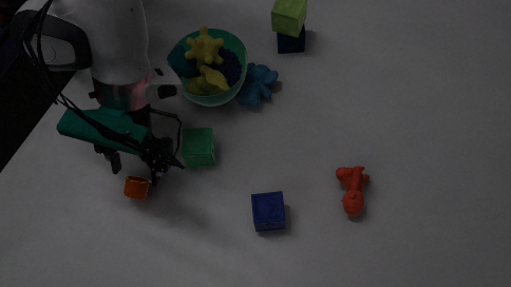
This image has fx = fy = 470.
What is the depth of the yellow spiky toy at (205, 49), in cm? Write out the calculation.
True size: about 7.0 cm
Endpoints: (192, 37), (221, 64)
Size in the image = sqrt((221 - 192)^2 + (64 - 37)^2) = 40 px
Depth = focal length * true size / size in the image = 470 * 7.0 / 40 = 82.2 cm
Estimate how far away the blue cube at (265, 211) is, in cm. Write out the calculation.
True size: about 5.4 cm
Endpoints: (252, 213), (283, 209)
Size in the image = sqrt((283 - 252)^2 + (213 - 209)^2) = 31 px
Depth = focal length * true size / size in the image = 470 * 5.4 / 31 = 81.9 cm
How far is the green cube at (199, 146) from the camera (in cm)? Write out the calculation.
True size: about 7.4 cm
Endpoints: (199, 127), (199, 166)
Size in the image = 166 - 127 = 39 px
Depth = focal length * true size / size in the image = 470 * 7.4 / 39 = 89.2 cm
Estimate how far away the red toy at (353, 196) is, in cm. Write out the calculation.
True size: about 8.4 cm
Endpoints: (352, 167), (355, 216)
Size in the image = sqrt((355 - 352)^2 + (216 - 167)^2) = 49 px
Depth = focal length * true size / size in the image = 470 * 8.4 / 49 = 80.6 cm
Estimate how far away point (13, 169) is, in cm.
91.4
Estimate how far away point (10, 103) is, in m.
1.70
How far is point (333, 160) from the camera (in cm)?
87.0
